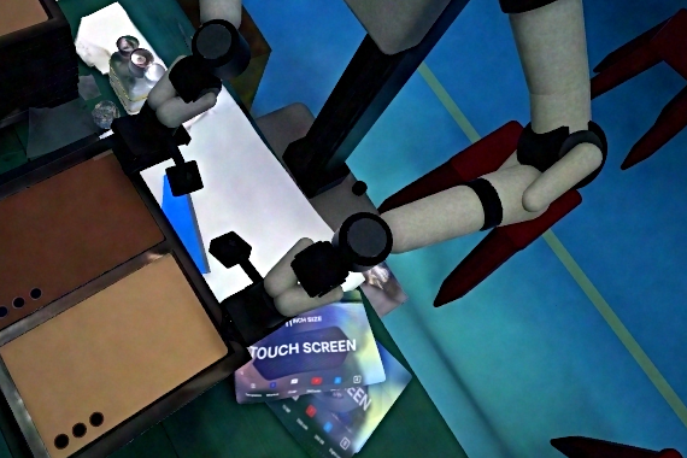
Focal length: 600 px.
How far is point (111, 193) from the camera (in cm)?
89.4
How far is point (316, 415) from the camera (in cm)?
94.3
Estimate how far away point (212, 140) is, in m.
1.12
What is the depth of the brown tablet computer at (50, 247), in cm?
89.7
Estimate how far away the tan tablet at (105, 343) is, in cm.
80.6
